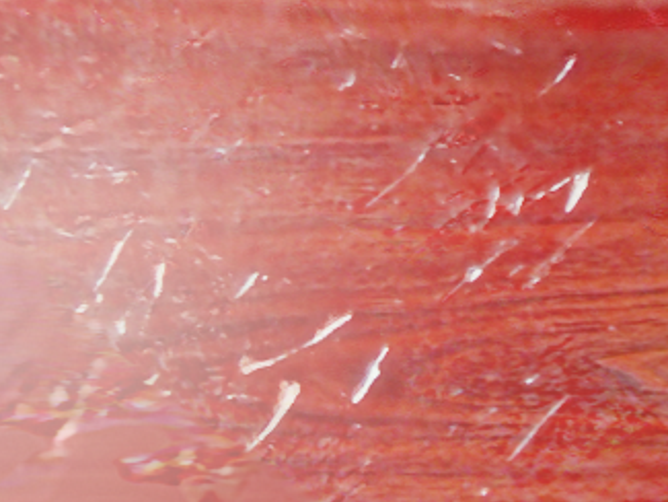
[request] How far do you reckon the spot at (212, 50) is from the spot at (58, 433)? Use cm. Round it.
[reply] 17
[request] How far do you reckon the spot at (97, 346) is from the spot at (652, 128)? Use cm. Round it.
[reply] 25
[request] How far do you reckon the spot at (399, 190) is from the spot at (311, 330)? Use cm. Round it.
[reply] 7
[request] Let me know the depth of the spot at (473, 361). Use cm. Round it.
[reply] 36
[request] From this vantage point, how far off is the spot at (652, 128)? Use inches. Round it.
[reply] 16
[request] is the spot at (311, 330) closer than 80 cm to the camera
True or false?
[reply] true
